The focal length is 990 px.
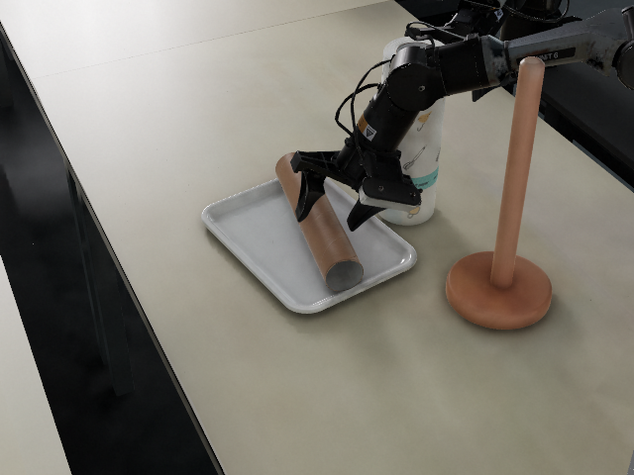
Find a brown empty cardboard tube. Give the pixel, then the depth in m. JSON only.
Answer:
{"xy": [322, 230], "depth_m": 1.246}

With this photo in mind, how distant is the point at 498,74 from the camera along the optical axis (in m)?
1.09

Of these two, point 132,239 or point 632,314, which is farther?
point 132,239

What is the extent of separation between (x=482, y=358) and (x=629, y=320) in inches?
7.76

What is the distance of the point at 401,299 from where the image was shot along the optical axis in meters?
1.23

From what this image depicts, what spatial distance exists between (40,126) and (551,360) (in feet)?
7.18

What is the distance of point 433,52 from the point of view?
1109 mm

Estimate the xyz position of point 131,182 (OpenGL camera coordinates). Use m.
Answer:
(-0.267, 0.079, -1.424)

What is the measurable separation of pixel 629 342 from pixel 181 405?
115.4cm

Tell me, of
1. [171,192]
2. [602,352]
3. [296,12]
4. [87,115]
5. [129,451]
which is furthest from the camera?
[129,451]

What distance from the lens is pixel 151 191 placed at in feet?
4.61

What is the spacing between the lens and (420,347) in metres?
1.16

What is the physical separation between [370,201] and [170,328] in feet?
0.93

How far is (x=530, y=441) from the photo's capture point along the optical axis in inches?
41.18

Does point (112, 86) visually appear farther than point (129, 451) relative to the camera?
No

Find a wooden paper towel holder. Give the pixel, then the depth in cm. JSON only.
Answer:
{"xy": [508, 287], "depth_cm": 120.9}

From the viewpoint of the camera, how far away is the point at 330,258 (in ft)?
3.96

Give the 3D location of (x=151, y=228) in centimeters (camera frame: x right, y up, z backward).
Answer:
(-22.4, 1.3, -133.9)

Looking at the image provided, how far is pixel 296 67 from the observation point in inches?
66.79
